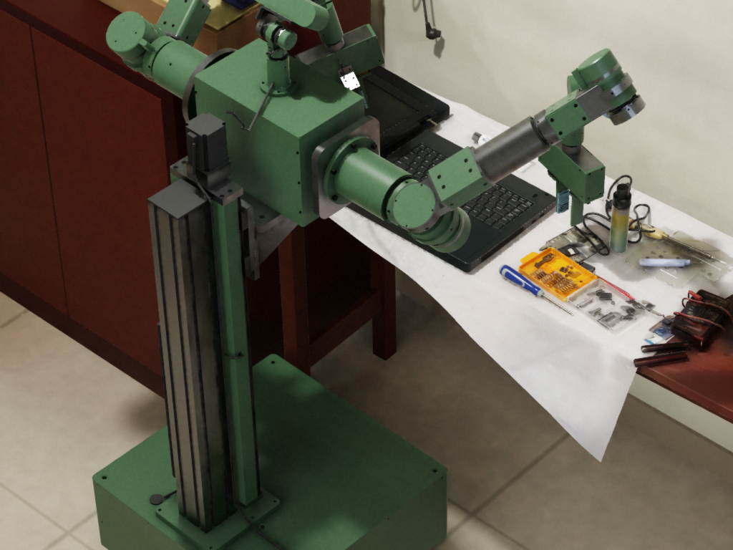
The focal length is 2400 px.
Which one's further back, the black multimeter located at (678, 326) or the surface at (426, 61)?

the surface at (426, 61)

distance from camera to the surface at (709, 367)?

approx. 4.29 meters

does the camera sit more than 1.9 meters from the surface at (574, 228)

yes

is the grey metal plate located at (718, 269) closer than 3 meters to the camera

no

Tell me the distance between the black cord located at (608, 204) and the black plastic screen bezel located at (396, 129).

approx. 0.46 meters

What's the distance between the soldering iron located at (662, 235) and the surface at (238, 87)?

approx. 0.88 meters

